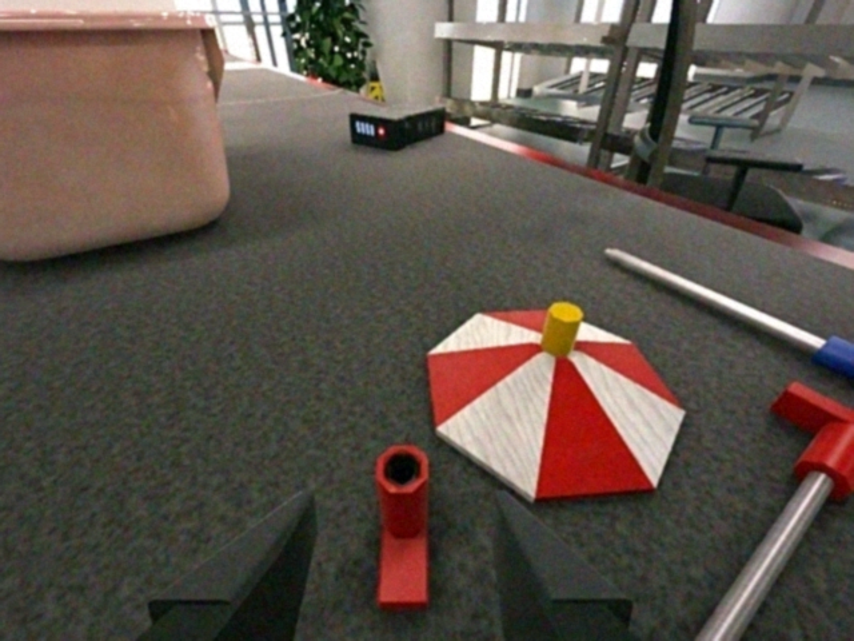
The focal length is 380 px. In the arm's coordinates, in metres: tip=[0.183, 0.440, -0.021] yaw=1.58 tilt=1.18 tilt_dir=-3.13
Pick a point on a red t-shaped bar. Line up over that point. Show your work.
Red t-shaped bar: pixel (400, 586)
Spot straight below the gripper: (411, 620)
Offset right in the picture ≈ -0.003 m
Offset up in the picture ≈ 0.006 m
Picture right, in the arm's axes = (cos(yaw), sin(yaw)) = (cos(1.58), sin(1.58)) = (-0.009, 1.000)
Picture up, in the arm's axes = (-sin(yaw), cos(yaw)) = (-1.000, -0.009)
Move = offset right × picture right + offset up × picture up = -0.003 × (-0.009, 1.000) + 0.006 × (-1.000, -0.009) = (-0.006, -0.003) m
New position = tip + move = (0.183, 0.440) + (-0.006, -0.003) = (0.177, 0.437) m
Distance to move = √((-0.006)² + (-0.003)²) = 0.007 m
Lined up to begin with (within 0.02 m)? 0.007 < 0.02, so yes
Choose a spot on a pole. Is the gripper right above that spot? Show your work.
Pole: pixel (837, 349)
Spot straight below the gripper: (411, 620)
Offset right in the picture ≈ 0.209 m
Offset up in the picture ≈ 0.106 m
Picture right, in the arm's axes = (cos(yaw), sin(yaw)) = (cos(1.58), sin(1.58)) = (-0.009, 1.000)
Picture up, in the arm's axes = (-sin(yaw), cos(yaw)) = (-1.000, -0.009)
Move = offset right × picture right + offset up × picture up = 0.209 × (-0.009, 1.000) + 0.106 × (-1.000, -0.009) = (-0.108, 0.208) m
New position = tip + move = (0.183, 0.440) + (-0.108, 0.208) = (0.075, 0.648) m
Distance to move = √((-0.108)² + 0.208²) = 0.234 m
Lined up (within 0.02 m)? 0.234 ≥ 0.02, so no
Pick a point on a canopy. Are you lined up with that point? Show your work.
Canopy: pixel (561, 375)
Spot straight below the gripper: (411, 620)
Offset right in the picture ≈ 0.062 m
Offset up in the picture ≈ 0.077 m
Picture right, in the arm's axes = (cos(yaw), sin(yaw)) = (cos(1.58), sin(1.58)) = (-0.009, 1.000)
Picture up, in the arm's axes = (-sin(yaw), cos(yaw)) = (-1.000, -0.009)
Move = offset right × picture right + offset up × picture up = 0.062 × (-0.009, 1.000) + 0.077 × (-1.000, -0.009) = (-0.078, 0.061) m
New position = tip + move = (0.183, 0.440) + (-0.078, 0.061) = (0.105, 0.501) m
Distance to move = √((-0.078)² + 0.061²) = 0.099 m
Lined up (within 0.02 m)? 0.099 ≥ 0.02, so no
